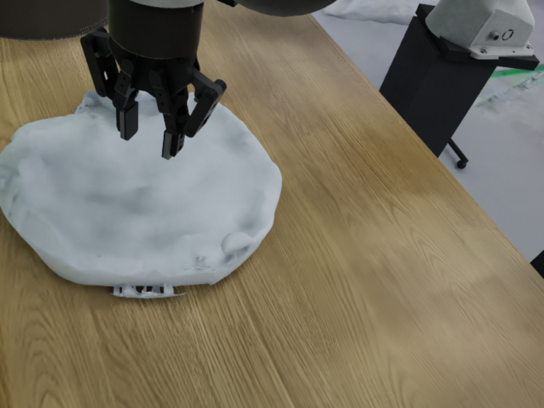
- How distant is the black clothes rail at (453, 145) from point (32, 380)? Spell it out.
- One hundred seventy-eight centimetres
- Between point (345, 110) and point (71, 334), how far is it? Spell it out.
- Fifty centimetres
- Tell me the distance between point (292, 307) and point (273, 299). Spell it out.
- Two centimetres
